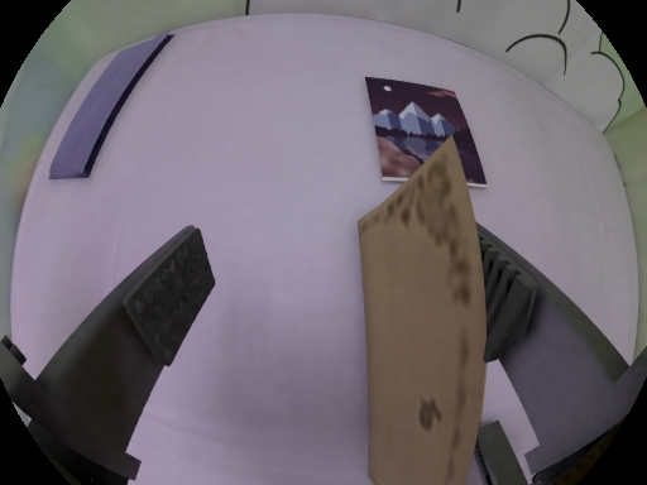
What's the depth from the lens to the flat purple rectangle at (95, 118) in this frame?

About 149 mm.

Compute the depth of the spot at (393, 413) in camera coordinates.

About 94 mm.

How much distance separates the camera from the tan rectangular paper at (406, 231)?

About 91 mm.

